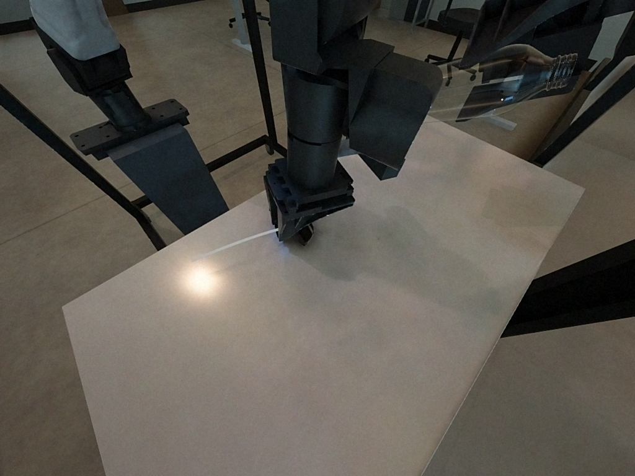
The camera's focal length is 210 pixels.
### Estimate the real-world distance between the clear spray bottle at (537, 71) and the point at (62, 263). [cm]
182.2 centimetres

### I'd like to know which is nearer the camera: the point at (307, 30) or the clear spray bottle at (537, 71).
the point at (307, 30)

### please estimate depth for the point at (307, 456)
[cm]
20.7 centimetres

### depth of the point at (528, 331)
[cm]
41.2 centimetres

### How far back from the lens is the point at (62, 263) (cm)?
110.2 centimetres

### Quick one: depth of the point at (531, 98) (cm)?
25.8 centimetres

### What is the distance between the camera and the point at (358, 82) (cm)?
14.2 centimetres

